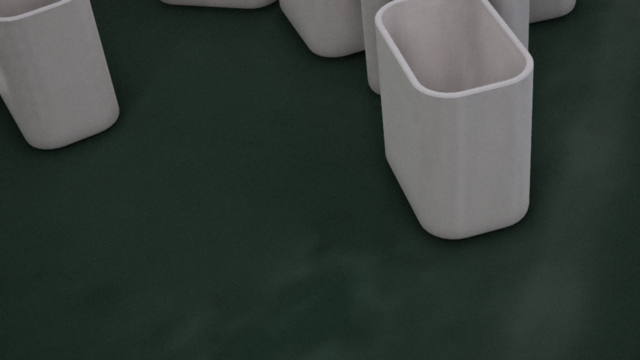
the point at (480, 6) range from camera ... 25.6 cm
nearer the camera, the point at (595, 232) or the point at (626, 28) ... the point at (595, 232)
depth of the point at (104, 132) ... 30.1 cm
